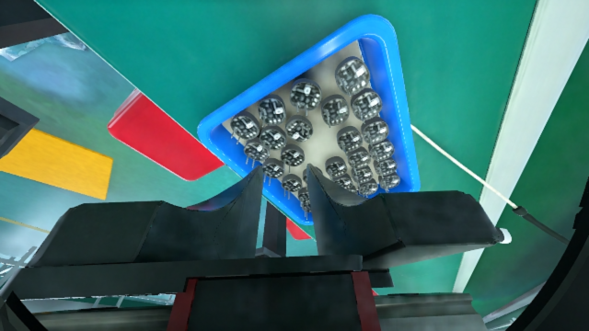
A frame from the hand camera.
How far away does the point at (547, 246) sit from the point where this was shot?
Options: 34 in | 19 in
-> 19 in
Work out whether the round grey module at (289, 158) or the point at (506, 252) is the more distant one.
Options: the round grey module at (289, 158) | the point at (506, 252)
-> the point at (506, 252)
From the camera, how far is the point at (433, 91)?
Options: 7 in | 3 in | 14 in
-> 7 in
Of the point at (556, 221) and the point at (439, 17), which is a longer way from the camera?
Options: the point at (439, 17) | the point at (556, 221)
-> the point at (556, 221)
What's the depth to the point at (213, 97)?
Options: 3 in | 27 in | 7 in | 13 in
-> 7 in
Looking at this photo, what's the depth of the point at (333, 80)?
Options: 4 in | 6 in
-> 6 in
